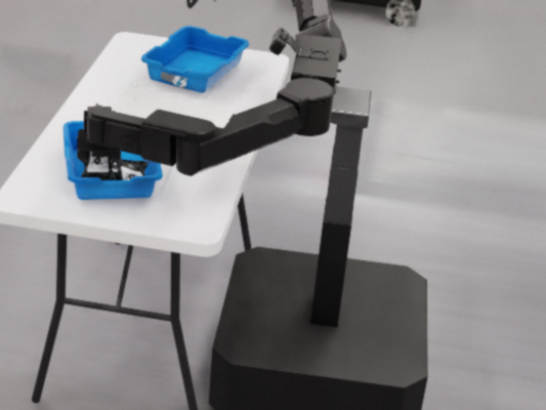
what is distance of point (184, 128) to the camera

Point (184, 128) sits about 2.60 m away.

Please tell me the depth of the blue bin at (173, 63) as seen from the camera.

I'd estimate 3.65 m.

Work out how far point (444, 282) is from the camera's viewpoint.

Close to 4.05 m.

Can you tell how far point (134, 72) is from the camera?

Around 3.58 m.

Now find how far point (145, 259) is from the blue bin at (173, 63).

It comes to 0.75 m.

